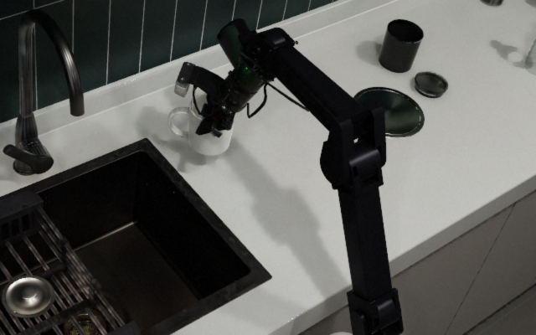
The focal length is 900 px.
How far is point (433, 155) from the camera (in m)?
1.905
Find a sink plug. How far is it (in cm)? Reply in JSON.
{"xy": [18, 296], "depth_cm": 156.2}
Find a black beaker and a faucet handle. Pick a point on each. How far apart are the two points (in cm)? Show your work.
Black beaker: pixel (398, 56), depth ≈ 204.5 cm
Faucet handle: pixel (43, 161), depth ≈ 160.1 cm
Gap across the image ≈ 73.3 cm
Depth gap = 204.5 − 160.1 = 44.4 cm
Straight-line distance = √(gap across the image² + depth gap²) = √(73.3² + 44.4²) = 85.7 cm
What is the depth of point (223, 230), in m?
1.662
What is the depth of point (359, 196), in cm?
139.9
